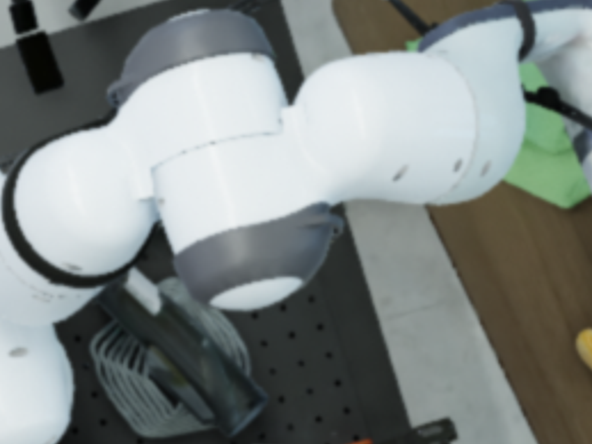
1. Pixel 172,51 closer than pixel 366,312?
Yes.
2. Pixel 476,326 closer than pixel 152,12?
No.
3. Pixel 236,426 closer than pixel 348,129?
No.
4. distance camera pixel 549,19
Report lengths in feet.
11.9 ft.
5. Report the point-to-point distance between pixel 366,312 and pixel 152,12. Report lengths in feet.
1.1 ft.
